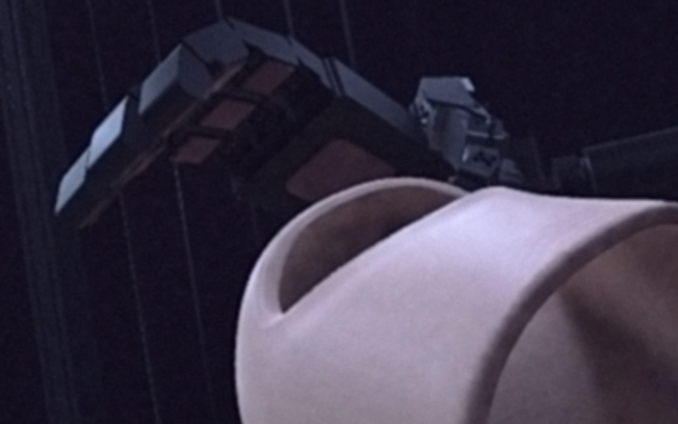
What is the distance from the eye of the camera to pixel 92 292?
1910 millimetres

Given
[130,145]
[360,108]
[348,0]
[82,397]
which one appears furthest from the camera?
[348,0]

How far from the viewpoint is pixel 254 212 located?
171.1 centimetres

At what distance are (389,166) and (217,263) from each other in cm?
126.7

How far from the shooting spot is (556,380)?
181mm

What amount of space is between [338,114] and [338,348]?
0.313 metres

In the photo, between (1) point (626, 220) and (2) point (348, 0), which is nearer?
(1) point (626, 220)

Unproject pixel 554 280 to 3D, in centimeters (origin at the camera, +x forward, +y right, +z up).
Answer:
(12.0, 3.7, -1.2)

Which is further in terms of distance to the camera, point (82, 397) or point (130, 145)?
point (82, 397)

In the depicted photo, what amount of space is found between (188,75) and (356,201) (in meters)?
0.123

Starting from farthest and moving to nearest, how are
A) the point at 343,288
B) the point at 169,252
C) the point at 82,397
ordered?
the point at 169,252 > the point at 82,397 > the point at 343,288

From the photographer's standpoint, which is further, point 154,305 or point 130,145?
point 154,305

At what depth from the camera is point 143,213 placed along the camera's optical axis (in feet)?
5.970

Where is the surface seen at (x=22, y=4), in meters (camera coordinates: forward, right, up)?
(1.649, -0.688, 0.452)

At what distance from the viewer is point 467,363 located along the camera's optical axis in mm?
115

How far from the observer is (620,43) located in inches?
56.68

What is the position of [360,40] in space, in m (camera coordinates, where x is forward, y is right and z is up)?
(1.647, 0.051, 0.391)

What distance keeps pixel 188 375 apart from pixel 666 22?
1316 mm

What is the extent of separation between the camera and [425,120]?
0.501 metres

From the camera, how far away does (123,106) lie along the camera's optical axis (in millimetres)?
336

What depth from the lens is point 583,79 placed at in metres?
1.474

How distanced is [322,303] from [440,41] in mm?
1524

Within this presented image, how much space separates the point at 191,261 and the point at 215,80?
1419 mm
